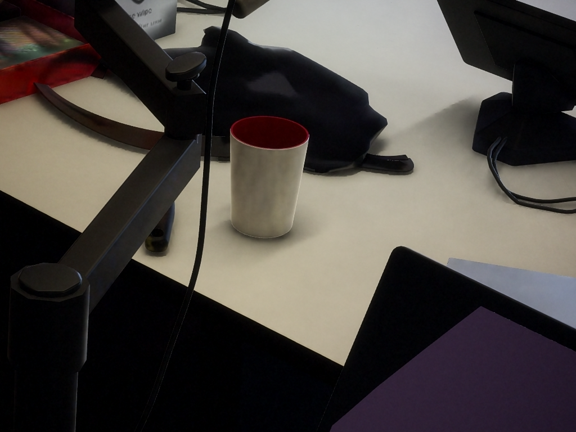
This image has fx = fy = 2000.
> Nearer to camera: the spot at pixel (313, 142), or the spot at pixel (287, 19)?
The spot at pixel (313, 142) is closer.
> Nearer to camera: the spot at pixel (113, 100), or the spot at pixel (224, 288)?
The spot at pixel (224, 288) is closer.
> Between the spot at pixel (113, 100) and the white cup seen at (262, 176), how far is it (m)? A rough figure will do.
That's roughly 0.4 metres.
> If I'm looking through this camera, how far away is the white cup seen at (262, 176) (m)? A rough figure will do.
I'd say 2.1 metres.
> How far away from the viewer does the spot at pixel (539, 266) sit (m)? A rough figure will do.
2.1 metres.
